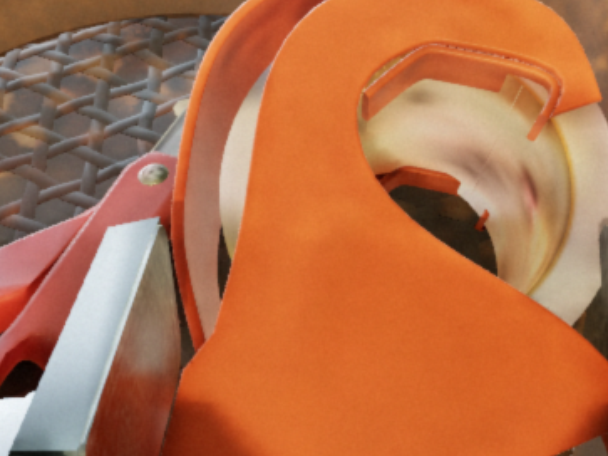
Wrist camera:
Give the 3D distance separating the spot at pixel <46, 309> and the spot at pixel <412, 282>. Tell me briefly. roughly 3.8 inches
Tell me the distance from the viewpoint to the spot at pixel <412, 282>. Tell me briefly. 4.0 inches.
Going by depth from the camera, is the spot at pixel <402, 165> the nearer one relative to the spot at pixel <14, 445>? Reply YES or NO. NO
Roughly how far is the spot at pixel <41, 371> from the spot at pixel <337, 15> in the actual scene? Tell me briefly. Around 4.4 inches, point to point.
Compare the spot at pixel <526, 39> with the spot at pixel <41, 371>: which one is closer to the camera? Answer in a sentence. It's the spot at pixel <526, 39>.
